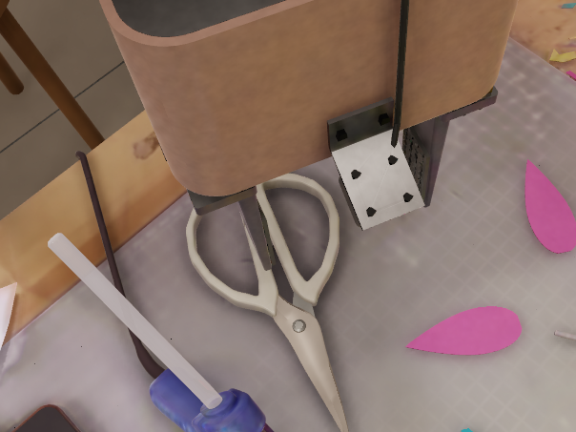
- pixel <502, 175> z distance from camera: 49 cm
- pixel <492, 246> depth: 47 cm
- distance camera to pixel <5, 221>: 50 cm
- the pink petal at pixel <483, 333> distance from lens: 44 cm
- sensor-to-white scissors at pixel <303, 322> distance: 44 cm
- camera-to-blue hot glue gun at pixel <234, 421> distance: 33 cm
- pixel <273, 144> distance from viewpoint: 31 cm
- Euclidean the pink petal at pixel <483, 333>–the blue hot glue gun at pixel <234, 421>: 17 cm
